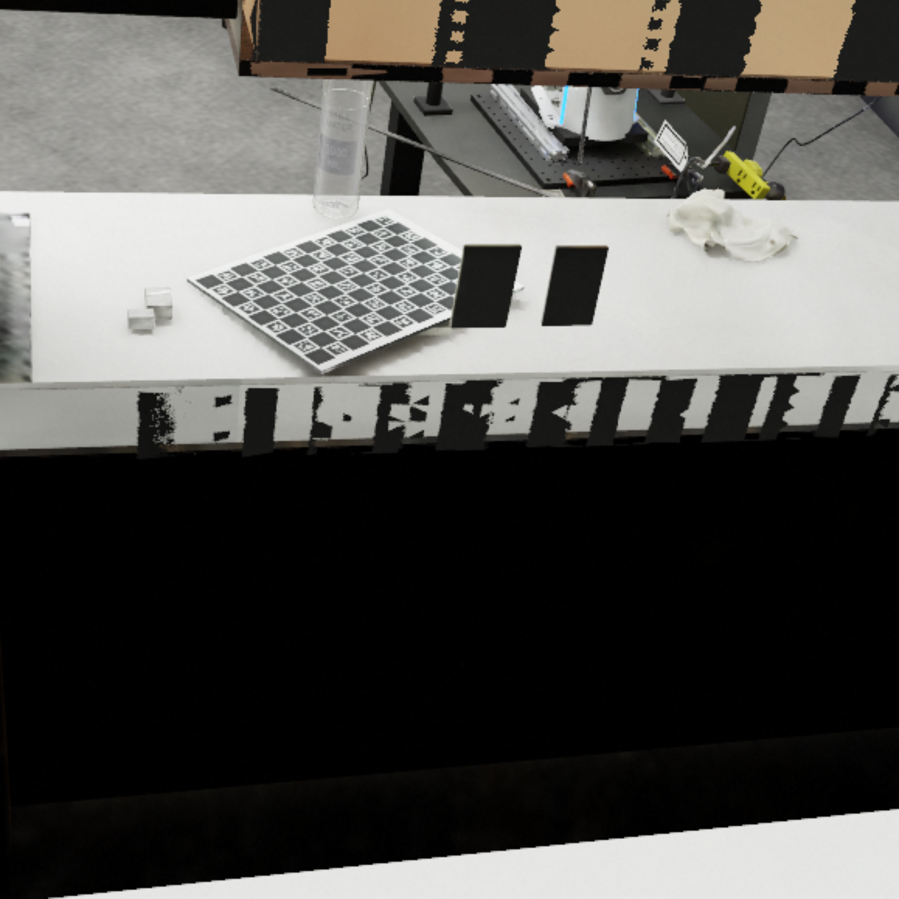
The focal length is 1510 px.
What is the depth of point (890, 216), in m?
2.59
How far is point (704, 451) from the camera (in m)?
2.04
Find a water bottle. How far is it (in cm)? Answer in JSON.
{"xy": [340, 103], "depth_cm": 220.0}
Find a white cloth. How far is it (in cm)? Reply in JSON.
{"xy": [718, 227], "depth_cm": 243.7}
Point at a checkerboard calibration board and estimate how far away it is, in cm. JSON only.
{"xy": [342, 297], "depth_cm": 211.9}
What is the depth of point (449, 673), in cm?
244.8
